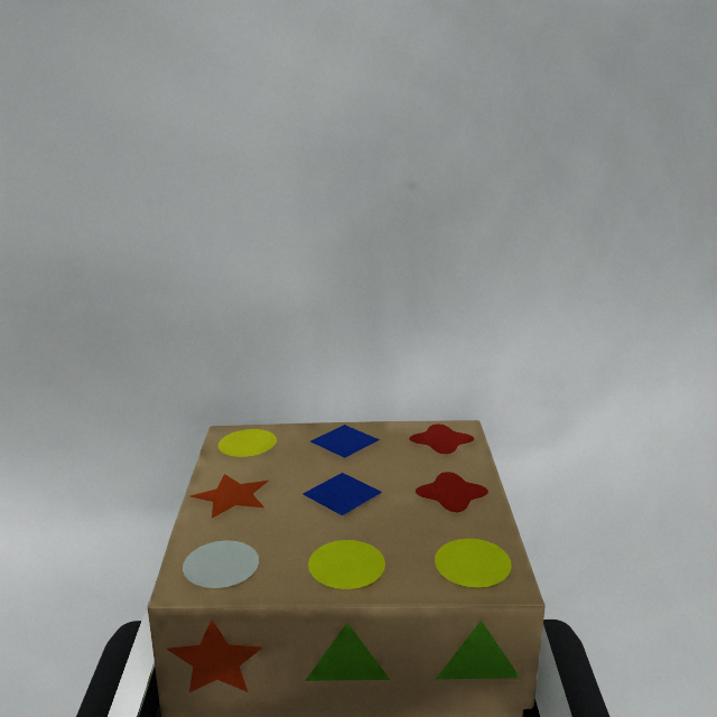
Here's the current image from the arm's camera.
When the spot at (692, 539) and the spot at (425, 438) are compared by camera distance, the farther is the spot at (692, 539).
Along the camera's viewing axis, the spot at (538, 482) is 20.2 centimeters out.
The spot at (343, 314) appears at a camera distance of 18.5 centimeters.
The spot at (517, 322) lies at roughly 18.6 centimeters from the camera.
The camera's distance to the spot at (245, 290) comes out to 18.2 centimeters.
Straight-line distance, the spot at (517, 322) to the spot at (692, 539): 8.1 centimeters.
